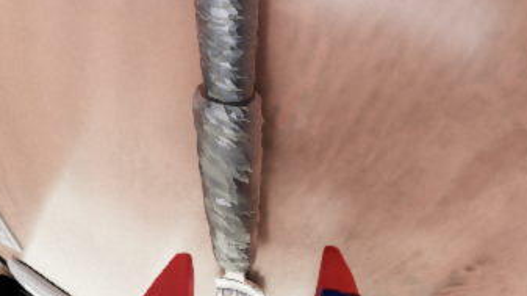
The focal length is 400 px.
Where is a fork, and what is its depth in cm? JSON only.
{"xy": [219, 154], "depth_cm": 10.7}
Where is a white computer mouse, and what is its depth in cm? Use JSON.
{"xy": [39, 290], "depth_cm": 36.9}
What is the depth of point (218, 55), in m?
0.087
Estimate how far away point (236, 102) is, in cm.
9.7
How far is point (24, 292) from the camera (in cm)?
46.9
